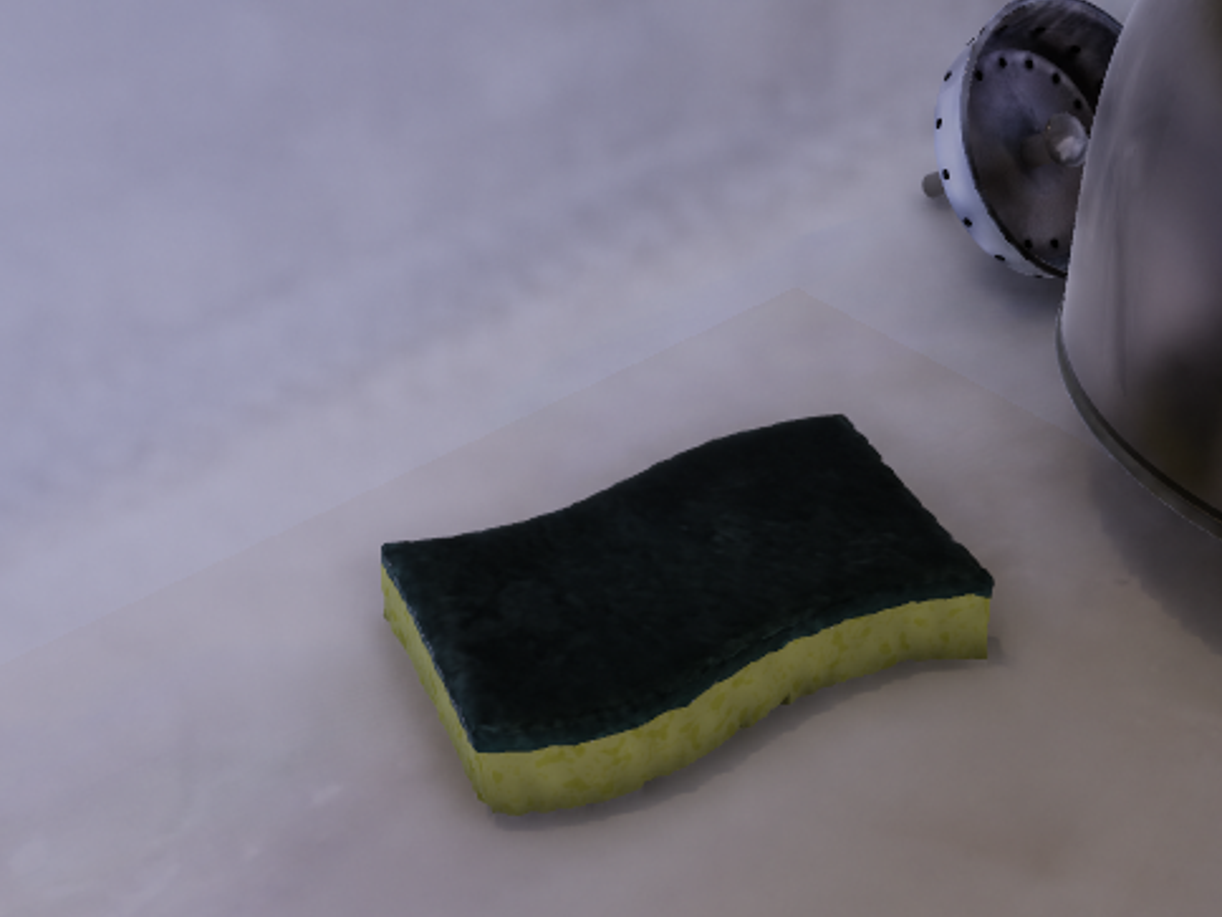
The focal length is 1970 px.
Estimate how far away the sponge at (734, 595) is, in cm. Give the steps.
Real size ~ 11.3 cm
Edge pixels: (427, 693), (943, 529)
Size in the image = sqrt((943 - 427)**2 + (693 - 529)**2) = 541 px
Depth = focal length * real size / size in the image = 1970 * 11.3 / 541 = 41.1 cm
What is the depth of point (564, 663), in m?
0.383
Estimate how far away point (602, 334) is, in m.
0.530
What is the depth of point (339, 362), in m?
0.508
